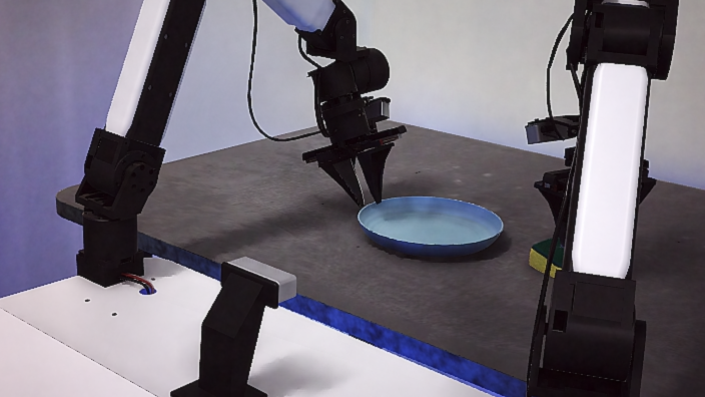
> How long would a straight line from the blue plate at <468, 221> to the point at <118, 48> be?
About 1.24 m, straight-line.
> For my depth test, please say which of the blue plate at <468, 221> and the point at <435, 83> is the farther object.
The point at <435, 83> is deeper.
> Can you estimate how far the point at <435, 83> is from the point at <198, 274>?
About 0.85 m.
